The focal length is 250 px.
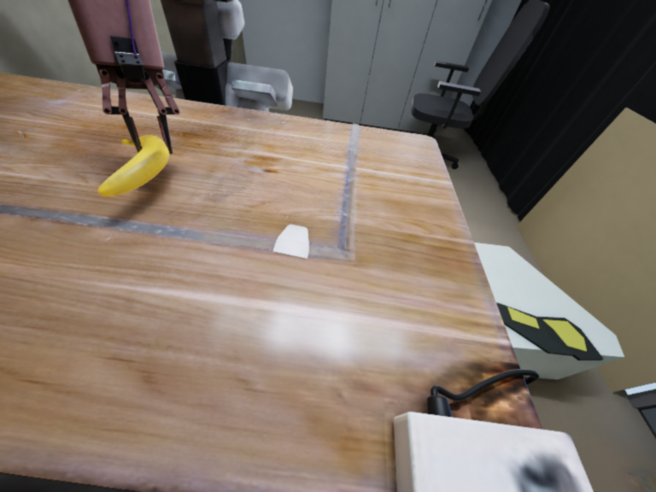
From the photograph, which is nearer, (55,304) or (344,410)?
(344,410)

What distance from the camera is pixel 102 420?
22.6cm

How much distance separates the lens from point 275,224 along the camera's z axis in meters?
0.408

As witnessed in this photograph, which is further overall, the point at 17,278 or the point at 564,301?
the point at 564,301

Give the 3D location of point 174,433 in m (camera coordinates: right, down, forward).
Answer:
(-0.137, 0.167, 0.225)

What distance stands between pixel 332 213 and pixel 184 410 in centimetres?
32.6

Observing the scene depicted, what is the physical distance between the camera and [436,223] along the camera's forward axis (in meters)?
0.449

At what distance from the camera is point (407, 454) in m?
0.202

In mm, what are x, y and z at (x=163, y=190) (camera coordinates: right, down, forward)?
(-283, -95, 434)

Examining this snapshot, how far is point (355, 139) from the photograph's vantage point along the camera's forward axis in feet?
2.062

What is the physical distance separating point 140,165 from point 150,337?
9.89 inches

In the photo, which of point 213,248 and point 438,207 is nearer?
point 213,248

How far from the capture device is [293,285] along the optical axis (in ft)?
1.104

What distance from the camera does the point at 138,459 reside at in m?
0.212

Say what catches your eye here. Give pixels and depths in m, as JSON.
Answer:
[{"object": "yellow banana", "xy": [159, 157], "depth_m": 0.395}]

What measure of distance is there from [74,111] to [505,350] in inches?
37.49

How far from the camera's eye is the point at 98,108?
60.5cm

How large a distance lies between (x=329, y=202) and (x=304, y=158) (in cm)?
15.1
